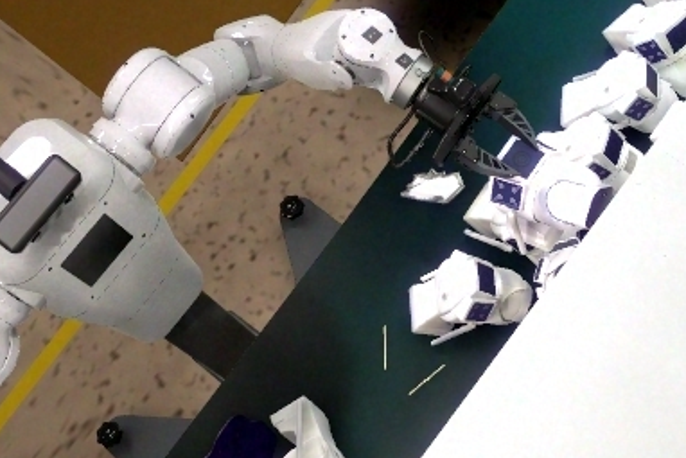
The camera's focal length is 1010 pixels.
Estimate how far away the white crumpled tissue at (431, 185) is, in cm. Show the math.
Physical span ≈ 9.1 cm
Edges: (410, 183), (461, 189)
Apparent span = √((461 − 410)² + (189 − 183)²) = 51 px
Distance from the camera = focal length × physical span ÷ apparent span = 1010 × 9.1 ÷ 51 = 180.2 cm
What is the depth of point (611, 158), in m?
1.569
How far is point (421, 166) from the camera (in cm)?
180.6
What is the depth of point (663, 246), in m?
1.053
